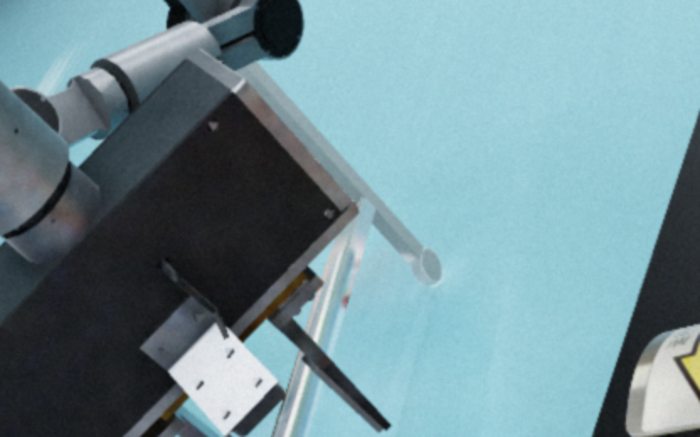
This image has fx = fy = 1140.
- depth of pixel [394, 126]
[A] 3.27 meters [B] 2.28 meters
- [B] 2.28 meters
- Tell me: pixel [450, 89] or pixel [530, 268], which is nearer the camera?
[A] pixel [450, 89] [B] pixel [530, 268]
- [B] pixel [530, 268]
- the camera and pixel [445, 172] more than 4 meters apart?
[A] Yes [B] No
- [B] No
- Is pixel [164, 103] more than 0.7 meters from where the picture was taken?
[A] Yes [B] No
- [B] No
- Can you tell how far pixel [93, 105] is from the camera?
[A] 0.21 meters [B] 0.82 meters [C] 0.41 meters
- [B] 0.82 meters
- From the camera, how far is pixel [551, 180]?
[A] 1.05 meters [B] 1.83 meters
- [B] 1.83 meters
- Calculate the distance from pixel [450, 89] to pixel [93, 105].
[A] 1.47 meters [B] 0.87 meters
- [A] 1.47 meters
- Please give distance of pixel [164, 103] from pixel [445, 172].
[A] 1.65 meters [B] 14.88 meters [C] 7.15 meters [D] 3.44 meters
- [A] 1.65 meters
